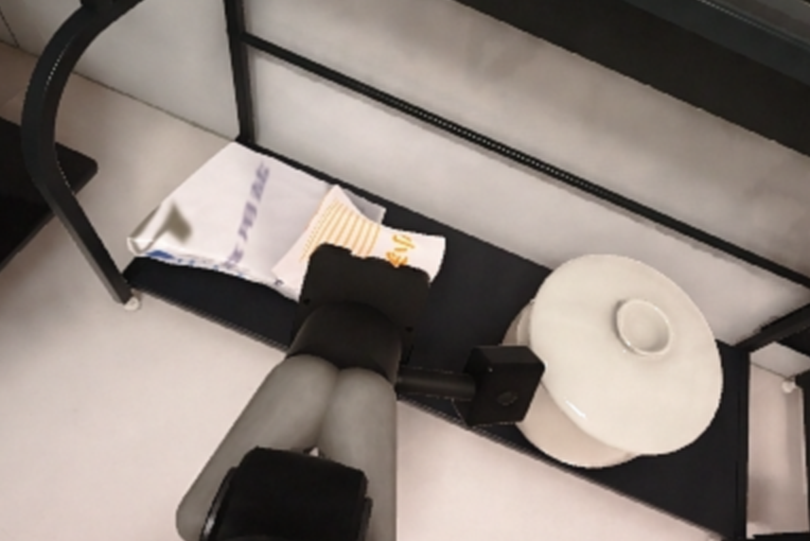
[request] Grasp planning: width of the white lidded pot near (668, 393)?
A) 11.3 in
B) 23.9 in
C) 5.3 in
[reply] C
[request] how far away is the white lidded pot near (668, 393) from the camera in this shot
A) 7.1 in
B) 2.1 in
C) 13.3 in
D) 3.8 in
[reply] C
